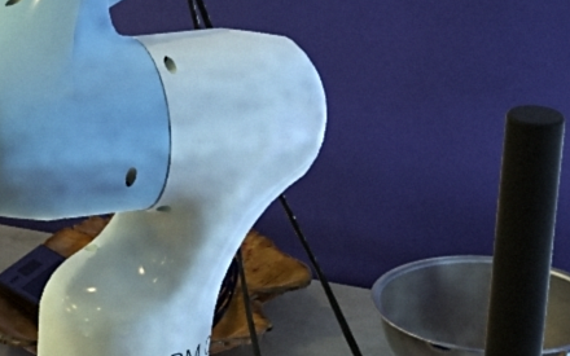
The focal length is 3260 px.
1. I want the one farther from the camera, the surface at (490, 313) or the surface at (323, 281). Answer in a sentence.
The farther one is the surface at (323, 281).
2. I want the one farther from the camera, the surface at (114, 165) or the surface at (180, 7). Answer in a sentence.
The farther one is the surface at (180, 7).
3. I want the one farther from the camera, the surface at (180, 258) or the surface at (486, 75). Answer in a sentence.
The farther one is the surface at (486, 75).
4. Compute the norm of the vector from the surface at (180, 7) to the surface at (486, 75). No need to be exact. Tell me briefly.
Approximately 0.3 m.
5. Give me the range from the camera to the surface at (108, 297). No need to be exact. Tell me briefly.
About 2.0 m.
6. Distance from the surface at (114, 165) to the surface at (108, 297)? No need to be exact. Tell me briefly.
~0.1 m
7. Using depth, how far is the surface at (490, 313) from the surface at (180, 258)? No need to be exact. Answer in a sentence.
My estimate is 0.4 m.
